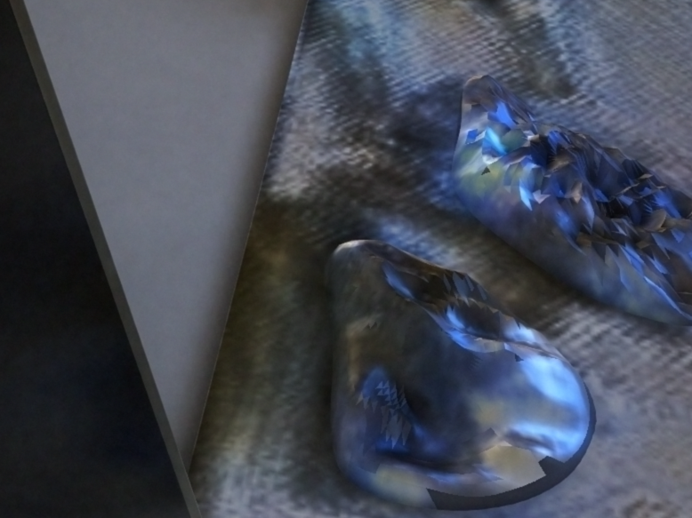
From this vantage point, how far off is the surface at x=274, y=370? -> 16.4 inches.
Need depth of the surface at x=381, y=470 from the camera. -> 15.3 inches.
farther from camera: the surface at x=547, y=289 than the surface at x=19, y=329? -> Yes.
How far does the surface at x=565, y=170 lie from the point of view of this shot? -> 18.2 inches.
Now determine: the surface at x=200, y=443 or the surface at x=24, y=174, which is farther from the camera? -> The surface at x=200, y=443.
what's the real distance the surface at x=381, y=470 to the surface at x=565, y=170 -> 4.6 inches.
